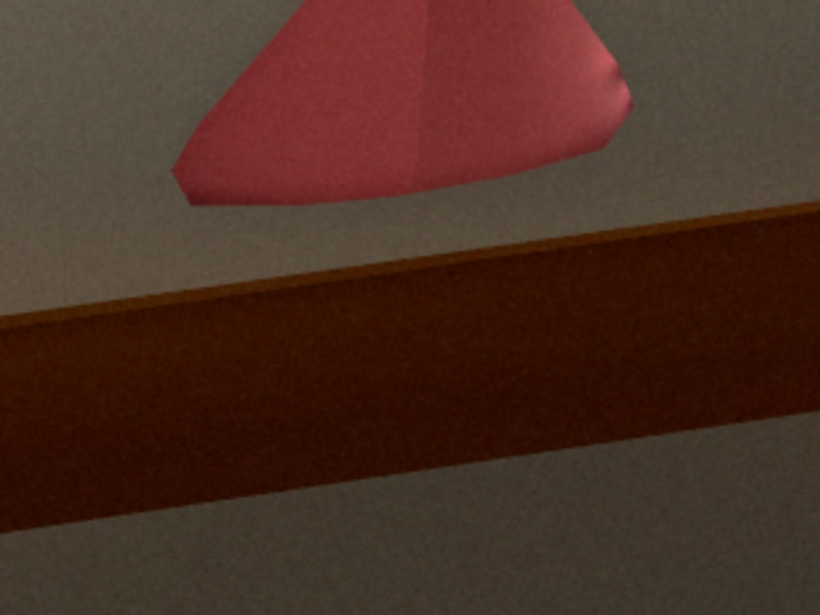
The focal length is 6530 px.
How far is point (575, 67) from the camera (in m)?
0.500
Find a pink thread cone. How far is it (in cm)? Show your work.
Location: (429, 78)
Edge pixels: (215, 102), (632, 102)
Size in pixels = 632 - 215 = 417 px
True size ≈ 3.3 cm
Depth = focal length · true size / size in pixels = 6530 · 3.3 / 417 = 51.7 cm
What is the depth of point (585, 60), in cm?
50.0
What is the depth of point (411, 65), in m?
0.495
